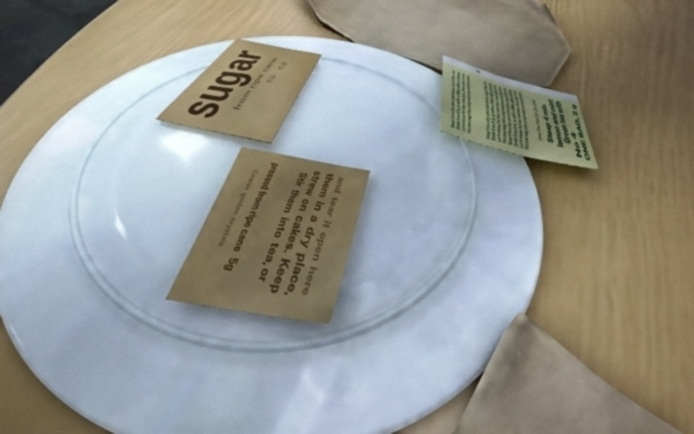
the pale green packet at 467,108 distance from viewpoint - 0.182 m
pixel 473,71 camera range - 0.202 m
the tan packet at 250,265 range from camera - 0.127 m
